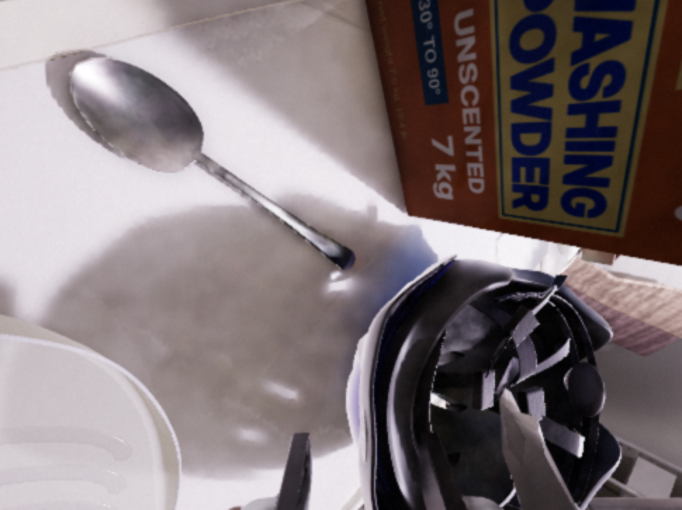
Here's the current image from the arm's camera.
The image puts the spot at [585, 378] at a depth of 0.275 m.
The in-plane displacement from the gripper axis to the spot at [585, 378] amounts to 0.192 m to the right and 0.048 m down.
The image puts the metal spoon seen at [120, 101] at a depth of 0.147 m.
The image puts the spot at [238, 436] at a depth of 0.235 m.
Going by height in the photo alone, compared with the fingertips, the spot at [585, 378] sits higher.
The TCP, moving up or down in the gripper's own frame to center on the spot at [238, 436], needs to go 0.067 m down.
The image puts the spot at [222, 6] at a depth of 0.161 m.
